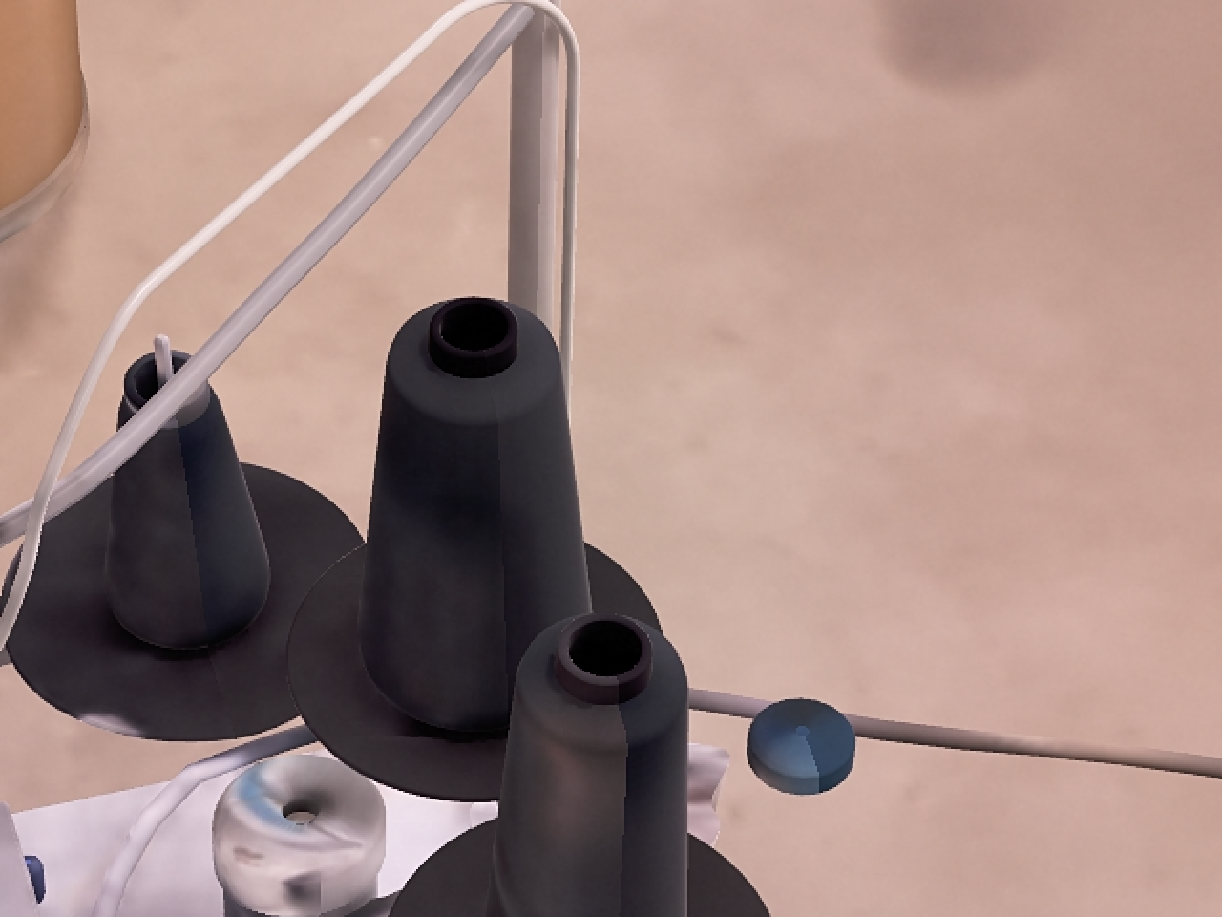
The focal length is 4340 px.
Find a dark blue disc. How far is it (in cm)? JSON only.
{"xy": [785, 736], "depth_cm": 158.9}
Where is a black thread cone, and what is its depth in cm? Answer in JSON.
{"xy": [466, 545], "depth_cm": 136.3}
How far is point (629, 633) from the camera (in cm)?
125.4
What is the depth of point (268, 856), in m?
1.537
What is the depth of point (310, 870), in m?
1.534
